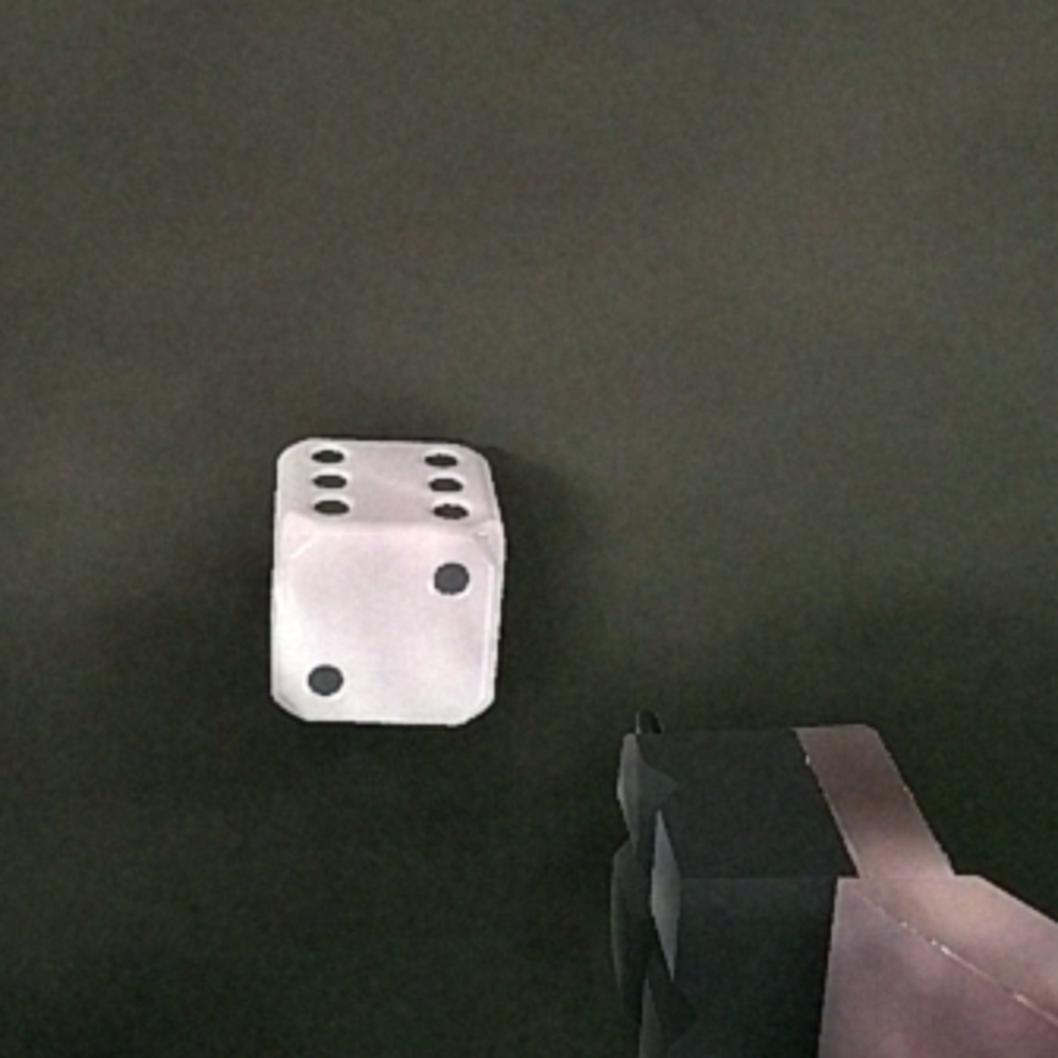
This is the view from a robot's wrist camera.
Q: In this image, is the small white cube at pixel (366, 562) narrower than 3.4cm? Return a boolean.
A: True
